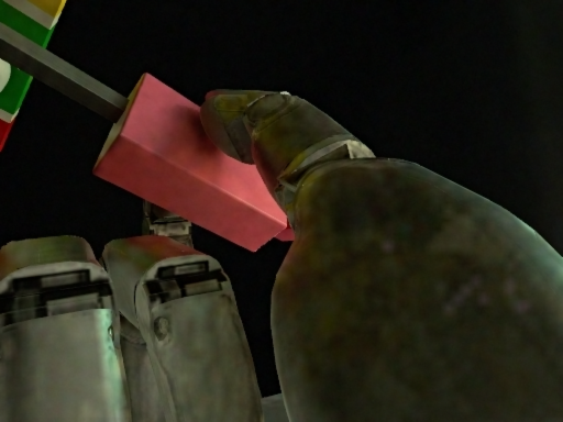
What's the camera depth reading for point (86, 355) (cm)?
4.9
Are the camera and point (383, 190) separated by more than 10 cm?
No.
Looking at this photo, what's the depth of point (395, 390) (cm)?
4.2
